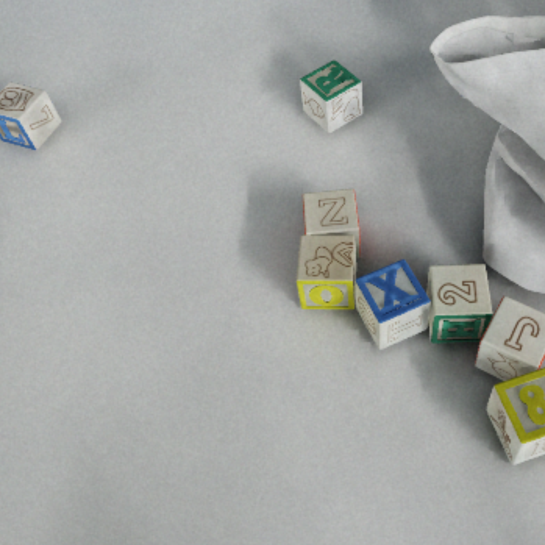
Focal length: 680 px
Prompt: What's the camera's distance to the letter block seen at <508, 353>? Round it.
Response: 32 centimeters.

Prompt: Depth check: is the surface at <160, 470> in front of the surface at <375, 67> from the camera's point of view?
Response: Yes.

Prompt: Which is farther away in this picture, the surface at <299, 347> or the surface at <416, 52>?
Response: The surface at <416, 52>.

Prompt: how far is the surface at <416, 52> from the letter block seen at <508, 353> in real life
Round it.
Response: 27 centimeters.

Prompt: So how far away from us is the surface at <364, 195> in this picture? Round it.
Response: 42 centimeters.

Prompt: How far is the surface at <414, 512> from the surface at <160, 470>? Round it.
Response: 12 centimeters.

